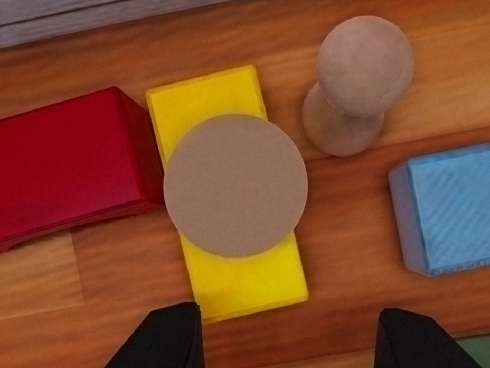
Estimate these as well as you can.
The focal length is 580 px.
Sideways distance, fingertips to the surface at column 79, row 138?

Left 5 cm

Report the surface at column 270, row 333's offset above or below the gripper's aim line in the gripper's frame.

Down 2 cm

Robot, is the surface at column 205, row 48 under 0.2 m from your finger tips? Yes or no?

Yes

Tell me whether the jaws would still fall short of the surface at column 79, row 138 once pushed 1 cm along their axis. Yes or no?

Yes

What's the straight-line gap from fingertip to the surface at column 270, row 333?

4 cm

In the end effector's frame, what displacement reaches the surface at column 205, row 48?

Left 2 cm, up 6 cm, forward 7 cm

